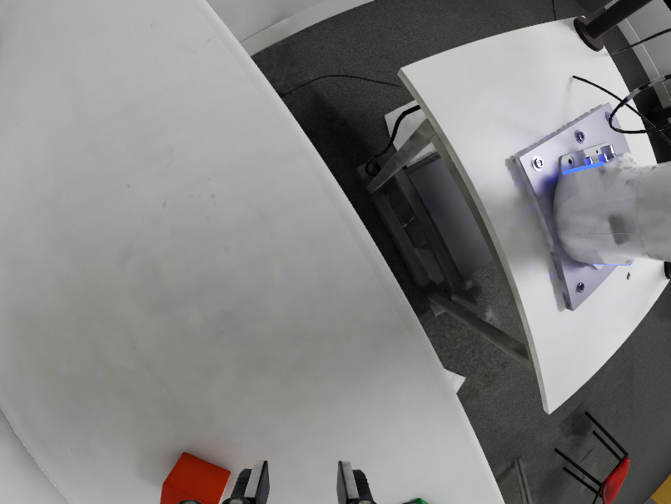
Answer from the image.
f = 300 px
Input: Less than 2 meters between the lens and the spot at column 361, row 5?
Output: Yes
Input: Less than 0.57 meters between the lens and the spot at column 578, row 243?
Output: Yes
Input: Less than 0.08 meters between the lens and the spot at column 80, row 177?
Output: No
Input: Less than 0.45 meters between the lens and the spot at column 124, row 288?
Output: Yes
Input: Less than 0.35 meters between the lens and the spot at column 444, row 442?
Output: Yes
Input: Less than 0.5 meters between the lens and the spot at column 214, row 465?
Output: Yes
